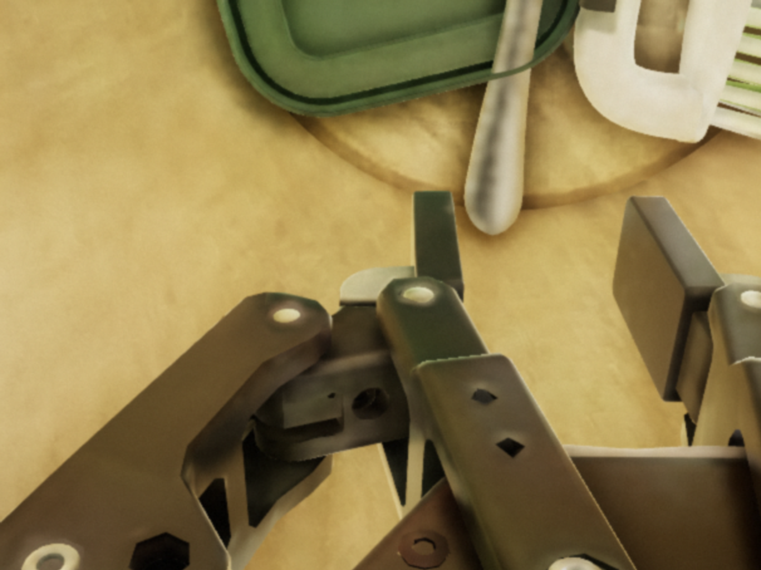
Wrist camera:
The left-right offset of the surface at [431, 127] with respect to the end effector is 0.6 in to the left.
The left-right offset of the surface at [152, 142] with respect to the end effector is 3.1 in to the left.
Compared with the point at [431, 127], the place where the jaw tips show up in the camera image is lower.
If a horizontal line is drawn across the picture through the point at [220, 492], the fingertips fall above it.
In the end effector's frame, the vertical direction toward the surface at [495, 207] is down.
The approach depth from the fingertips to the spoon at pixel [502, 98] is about 2.3 in.
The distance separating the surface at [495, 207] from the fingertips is 2.2 in.
